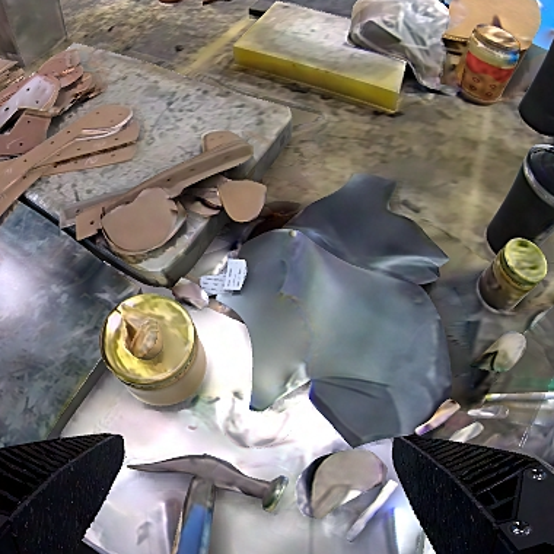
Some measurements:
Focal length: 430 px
left-right and up-down from the tool axis to the dark grey leather sheet at (354,283): Right: 9.3 cm, then up: 2.9 cm
left-right and up-down from the tool axis to the small jar at (516,260): Right: 27.3 cm, then up: 5.1 cm
left-right and up-down from the tool axis to pixel (289,271): Right: 2.6 cm, then up: 4.0 cm
left-right and up-down from the tool axis to pixel (207,266): Left: 6.5 cm, then up: 4.5 cm
